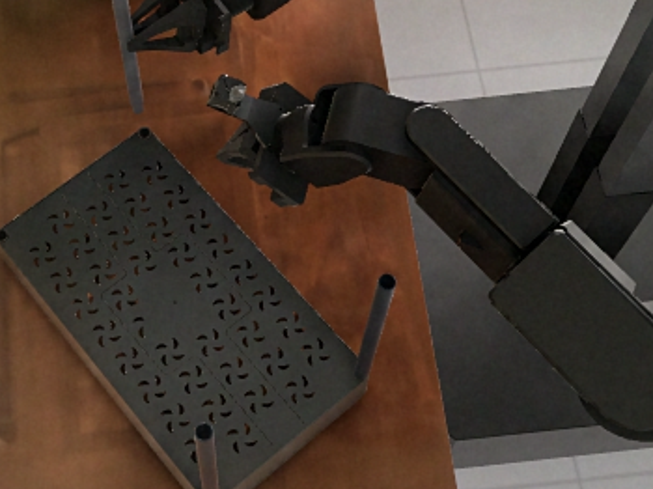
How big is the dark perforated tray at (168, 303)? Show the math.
True span ≈ 40.1 cm
Opposite edges: (74, 175), (294, 453)
Apparent span = sqrt((294 - 74)^2 + (453 - 175)^2) = 355 px
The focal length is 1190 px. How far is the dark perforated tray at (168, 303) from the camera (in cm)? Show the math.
Distance = focal length * true span / apparent span = 1190 * 40.1 / 355 = 134.4 cm
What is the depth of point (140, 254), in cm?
132.7
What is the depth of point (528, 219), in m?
0.987
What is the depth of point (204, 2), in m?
1.261
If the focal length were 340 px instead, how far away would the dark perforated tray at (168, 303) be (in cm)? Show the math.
Distance = focal length * true span / apparent span = 340 * 40.1 / 355 = 38.4 cm
